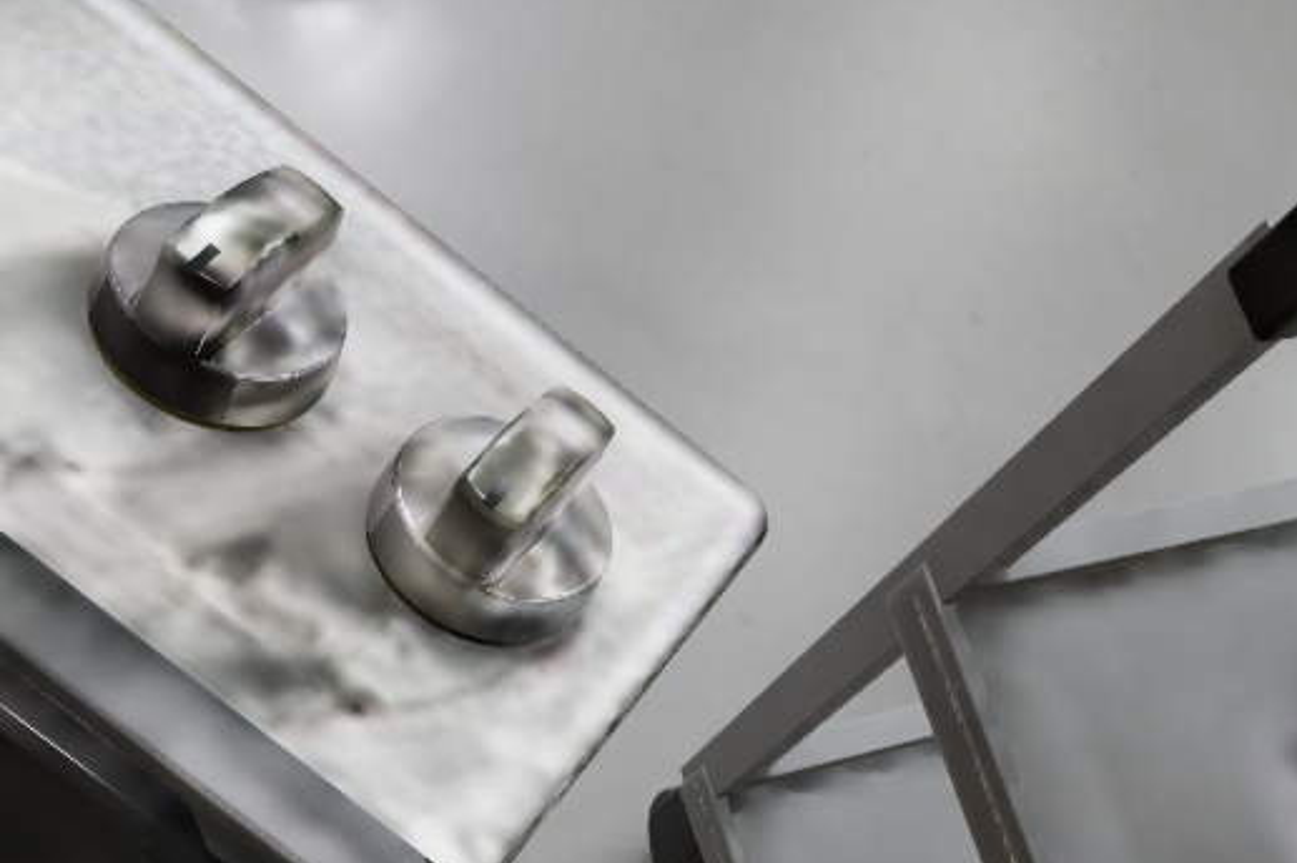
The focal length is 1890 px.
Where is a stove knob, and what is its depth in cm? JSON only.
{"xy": [201, 289], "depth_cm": 34.9}
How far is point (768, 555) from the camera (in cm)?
150.5
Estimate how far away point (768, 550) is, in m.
1.51
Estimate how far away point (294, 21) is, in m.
1.51
